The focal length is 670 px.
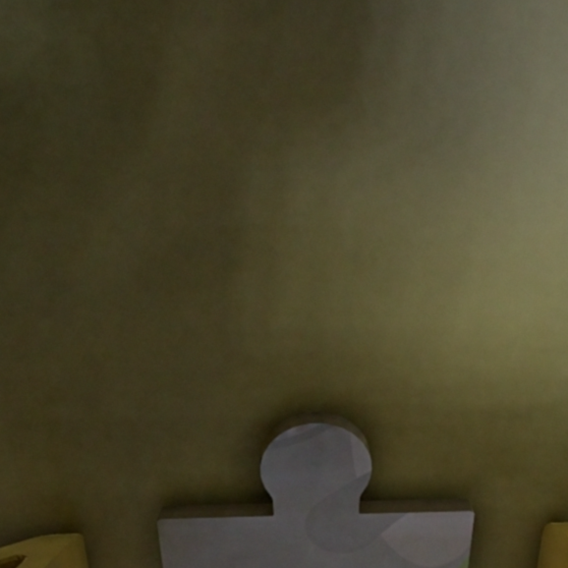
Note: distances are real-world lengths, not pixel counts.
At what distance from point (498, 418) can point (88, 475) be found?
53mm

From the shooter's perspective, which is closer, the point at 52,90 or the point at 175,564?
the point at 52,90

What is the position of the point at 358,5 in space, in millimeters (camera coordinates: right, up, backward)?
(7, 27, -66)

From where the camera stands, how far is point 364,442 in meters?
0.08

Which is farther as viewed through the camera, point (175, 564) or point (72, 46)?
point (175, 564)

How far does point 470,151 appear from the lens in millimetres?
71

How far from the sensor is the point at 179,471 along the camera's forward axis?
3.44 inches

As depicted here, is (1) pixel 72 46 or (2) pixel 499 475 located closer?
(1) pixel 72 46

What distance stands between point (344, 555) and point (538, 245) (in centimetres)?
4.8

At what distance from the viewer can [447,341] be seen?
8.0 cm

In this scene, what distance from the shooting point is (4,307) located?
78 mm

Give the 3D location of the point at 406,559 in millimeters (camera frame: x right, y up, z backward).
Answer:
(17, -37, -89)

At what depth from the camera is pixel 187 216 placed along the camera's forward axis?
0.243 feet

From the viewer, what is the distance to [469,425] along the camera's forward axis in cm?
8.4

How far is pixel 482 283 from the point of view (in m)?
0.08

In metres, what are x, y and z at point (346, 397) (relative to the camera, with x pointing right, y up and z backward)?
(0.008, -0.014, -0.083)

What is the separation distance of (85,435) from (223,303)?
26mm

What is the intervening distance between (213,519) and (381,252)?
0.04 m

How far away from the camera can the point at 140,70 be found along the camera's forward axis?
0.223 feet

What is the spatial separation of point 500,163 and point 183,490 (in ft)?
0.19
